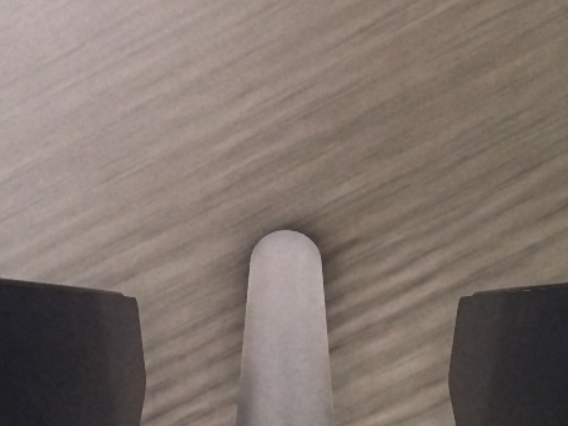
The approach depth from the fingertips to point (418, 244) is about 1.1 inches.
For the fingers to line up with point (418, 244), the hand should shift 0.6 inches right.
